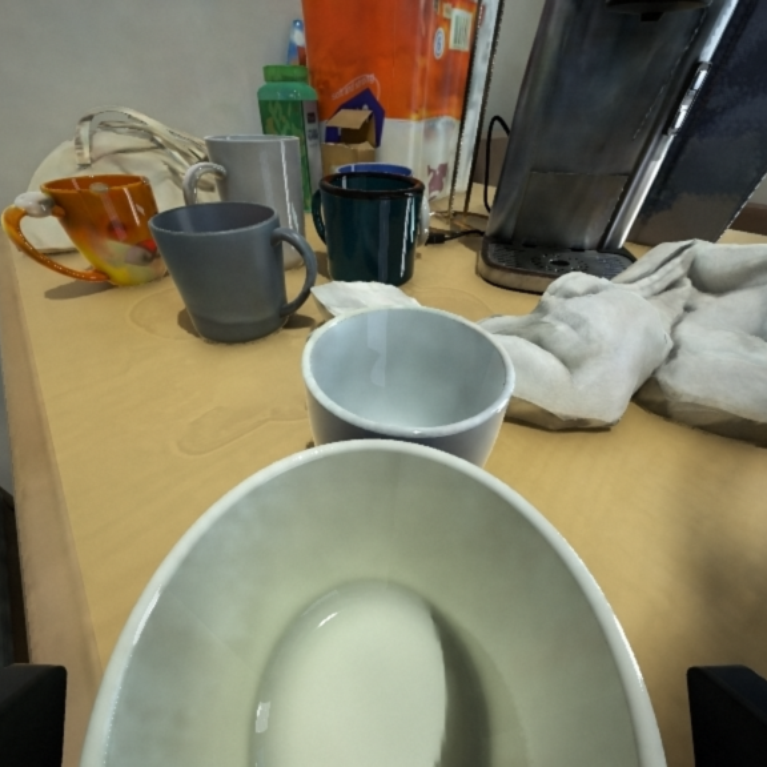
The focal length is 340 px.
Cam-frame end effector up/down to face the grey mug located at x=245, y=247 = Up.
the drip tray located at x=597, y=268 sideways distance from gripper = Right 23.8 cm.
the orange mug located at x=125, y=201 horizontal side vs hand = Left.
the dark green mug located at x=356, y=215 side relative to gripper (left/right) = Left.
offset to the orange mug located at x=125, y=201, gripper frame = Left 22.4 cm; up 23.7 cm; forward 22.5 cm.
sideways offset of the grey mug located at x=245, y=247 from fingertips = Left 8.7 cm.
